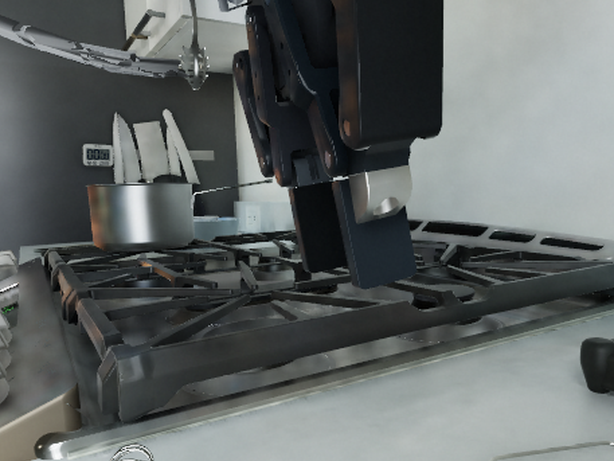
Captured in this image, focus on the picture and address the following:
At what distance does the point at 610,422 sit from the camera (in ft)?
0.89

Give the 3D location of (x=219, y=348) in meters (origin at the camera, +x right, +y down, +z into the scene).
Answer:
(-0.051, 0.071, 0.321)

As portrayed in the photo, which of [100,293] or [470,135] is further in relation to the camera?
[470,135]

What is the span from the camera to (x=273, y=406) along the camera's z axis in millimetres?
327

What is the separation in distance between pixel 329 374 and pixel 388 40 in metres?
0.27

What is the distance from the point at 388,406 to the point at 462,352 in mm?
109

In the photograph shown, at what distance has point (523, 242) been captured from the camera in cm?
67.7

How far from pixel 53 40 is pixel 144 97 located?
150.1cm

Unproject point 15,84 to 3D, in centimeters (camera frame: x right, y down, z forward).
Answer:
(-80.0, -40.6, 154.3)

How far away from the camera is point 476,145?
0.83 meters

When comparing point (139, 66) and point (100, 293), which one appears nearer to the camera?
point (139, 66)

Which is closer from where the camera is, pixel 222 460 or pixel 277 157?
pixel 277 157

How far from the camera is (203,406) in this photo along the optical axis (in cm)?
31.4

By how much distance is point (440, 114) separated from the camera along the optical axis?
14.3 centimetres

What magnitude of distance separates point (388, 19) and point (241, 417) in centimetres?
25.4

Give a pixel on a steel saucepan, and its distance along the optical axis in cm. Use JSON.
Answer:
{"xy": [163, 214], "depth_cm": 84.8}

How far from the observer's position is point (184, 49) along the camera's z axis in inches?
40.92

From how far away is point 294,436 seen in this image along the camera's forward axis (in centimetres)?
28.6
